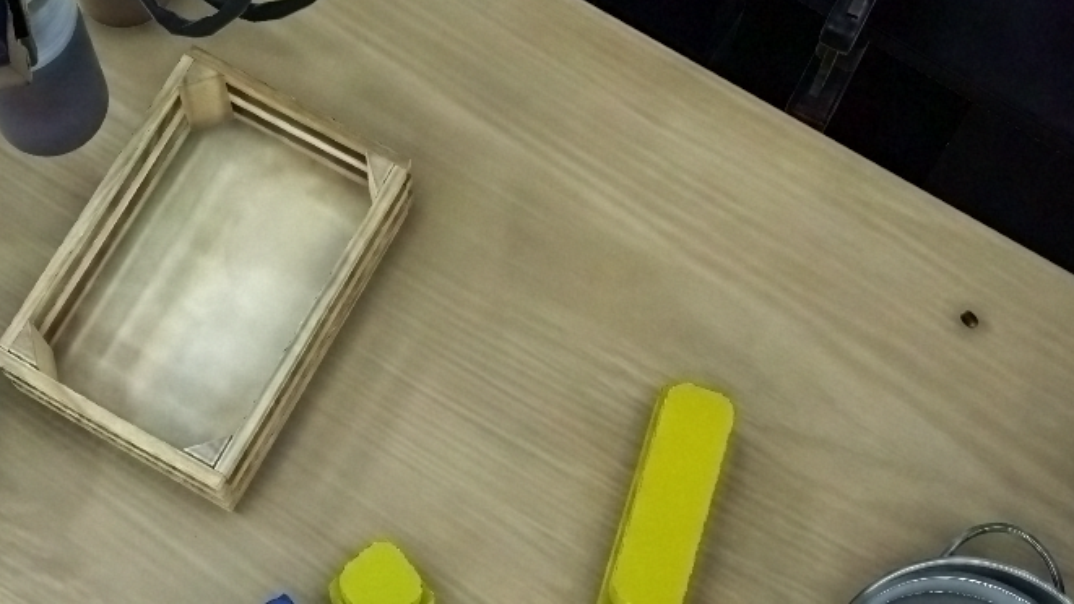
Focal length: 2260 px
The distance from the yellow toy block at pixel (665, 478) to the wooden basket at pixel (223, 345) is 201 millimeters.
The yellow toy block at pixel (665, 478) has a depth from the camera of 893 millimeters.
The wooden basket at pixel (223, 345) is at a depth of 978 millimeters.
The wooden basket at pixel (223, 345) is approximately 121 millimeters in width.
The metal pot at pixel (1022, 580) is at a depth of 876 millimeters.
